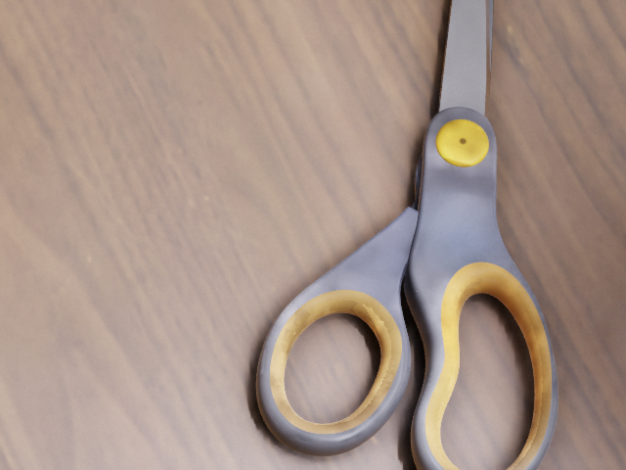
Tell me how far into the scene the point at 48,297 sits, measured from the camera.
It's about 65.0 cm away.
For this image, determine the depth of the point at 195,169.
67.4 cm.
So how far away from us is the point at 512,364 in this picture?
I'd estimate 66.4 cm.
